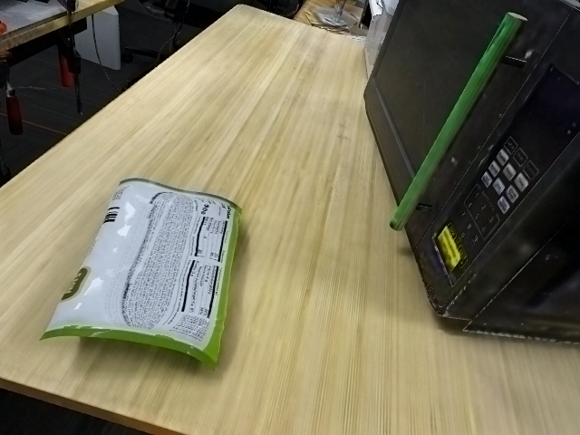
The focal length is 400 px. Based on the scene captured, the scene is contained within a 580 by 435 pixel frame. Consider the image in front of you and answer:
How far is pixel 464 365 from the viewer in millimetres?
343

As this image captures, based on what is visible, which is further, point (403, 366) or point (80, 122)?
point (80, 122)

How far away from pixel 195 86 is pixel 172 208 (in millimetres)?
315

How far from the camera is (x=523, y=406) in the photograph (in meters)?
0.327

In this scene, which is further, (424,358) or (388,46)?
(388,46)

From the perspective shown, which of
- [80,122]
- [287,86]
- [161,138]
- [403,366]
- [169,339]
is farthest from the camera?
[80,122]

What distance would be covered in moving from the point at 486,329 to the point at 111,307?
0.311m

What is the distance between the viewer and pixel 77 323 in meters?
0.252

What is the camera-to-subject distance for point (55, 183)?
0.384 m

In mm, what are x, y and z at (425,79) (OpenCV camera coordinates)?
(153, -156, 450)

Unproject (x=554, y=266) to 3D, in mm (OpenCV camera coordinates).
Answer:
(199, 37, 300)

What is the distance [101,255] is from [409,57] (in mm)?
426

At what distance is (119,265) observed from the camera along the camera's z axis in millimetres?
285

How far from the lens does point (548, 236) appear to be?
0.282 meters

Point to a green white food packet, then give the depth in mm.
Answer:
[155,239], 312 mm

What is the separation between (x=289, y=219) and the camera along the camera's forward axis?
426 mm

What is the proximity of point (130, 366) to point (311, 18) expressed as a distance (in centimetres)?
150.5

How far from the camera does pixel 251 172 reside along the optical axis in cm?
47.0
